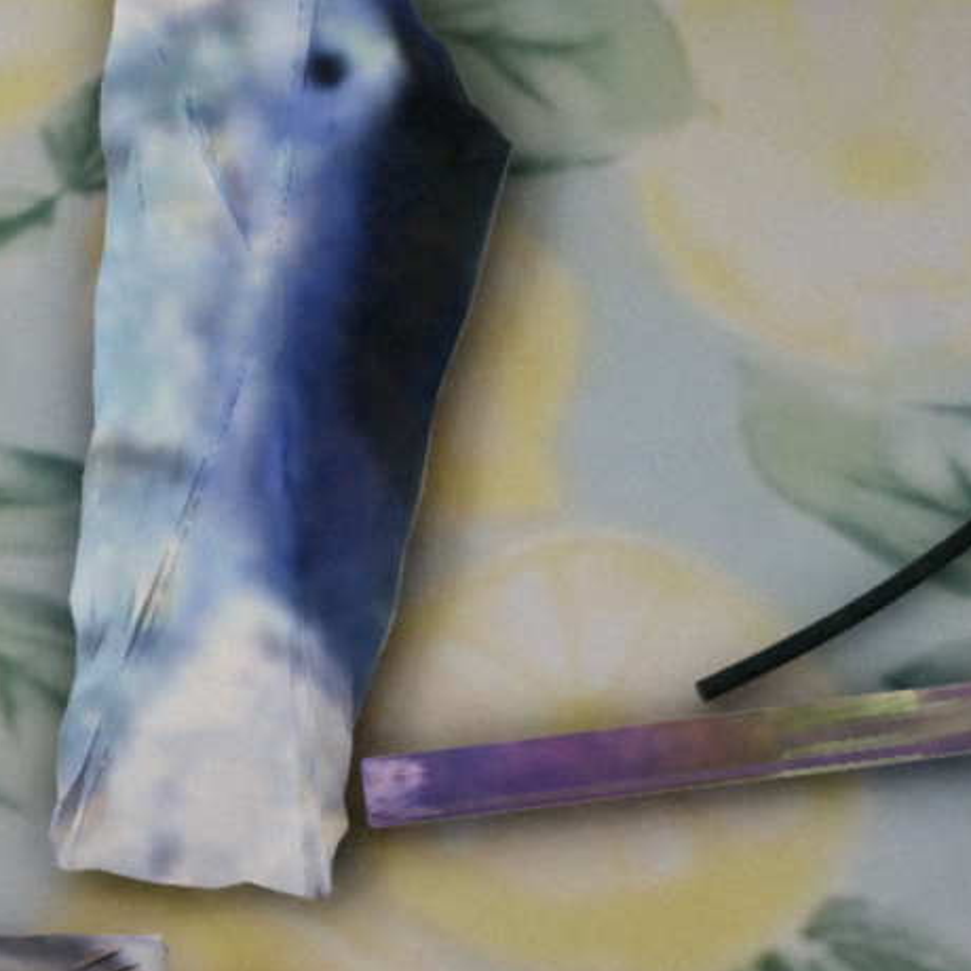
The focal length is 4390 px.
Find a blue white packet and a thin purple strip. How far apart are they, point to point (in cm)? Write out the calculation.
Blue white packet: at (256, 336), depth ≈ 62.1 cm
Thin purple strip: at (568, 782), depth ≈ 59.0 cm
Difference across the image ≈ 7.4 cm
Depth difference = 62.1 - 59.0 = 3.1 cm
Straight-line distance = √(difference across the image² + depth difference²) = √(7.4² + 3.1²) = 8.0 cm
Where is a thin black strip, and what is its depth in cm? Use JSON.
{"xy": [891, 585], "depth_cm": 60.5}
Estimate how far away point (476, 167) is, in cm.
63.6
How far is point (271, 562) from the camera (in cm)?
60.5
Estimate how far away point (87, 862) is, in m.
0.59
